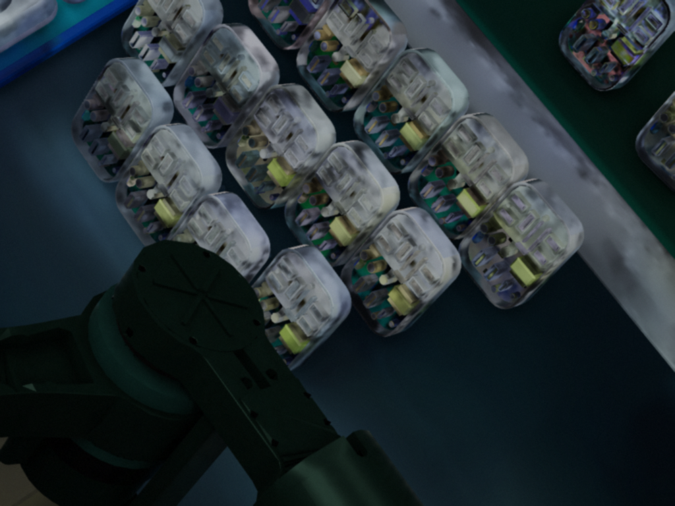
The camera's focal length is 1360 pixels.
Prompt: the depth at the spot at (169, 492) (millimetres)? Leave out the unit.
Response: 591

Prompt: Let me check the distance from the spot at (169, 492) to the spot at (301, 306). (Unit: millimetres) Leave out the unit.
Response: 308

Prompt: the depth at the spot at (536, 248) (millimetres)? Leave out the unit.
Response: 889

Prompt: What depth does the camera see the spot at (496, 175) at (millimetres)? Leave out the unit.
Response: 902

Prompt: Does the spot at (301, 306) fall at a range of less than 600mm from the camera? Write 1 for yes and 0 for no.
Response: 0

